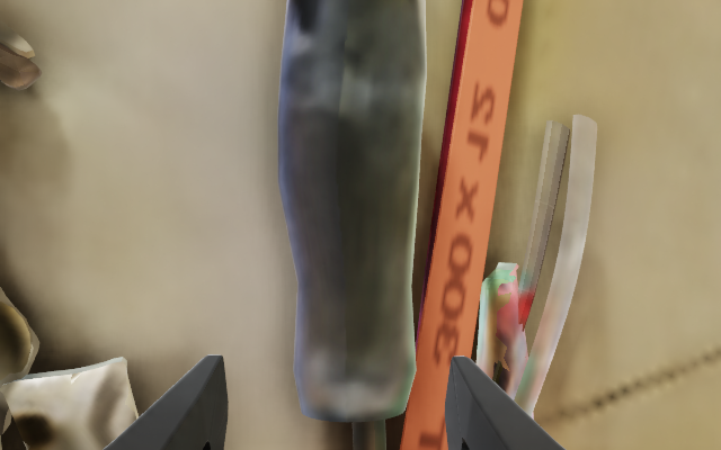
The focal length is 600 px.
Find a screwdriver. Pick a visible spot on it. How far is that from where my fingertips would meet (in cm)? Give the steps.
Where the fingertips would meet: at (337, 381), depth ≈ 11.0 cm
Screwdriver: at (323, 113), depth ≈ 12.0 cm
Ahead = object depth − fingertip depth = 12.0 − 11.0 = 1.0 cm
Right of the fingertips ≈ -0.3 cm
Down from the fingertips ≈ -5.1 cm
Total distance = √(ahead² + right² + down²) = √(1.0² + (-0.3)² + (-5.1)²) = 5.2 cm
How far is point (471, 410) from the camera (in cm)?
9.1
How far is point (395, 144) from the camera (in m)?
0.125
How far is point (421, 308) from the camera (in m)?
0.156
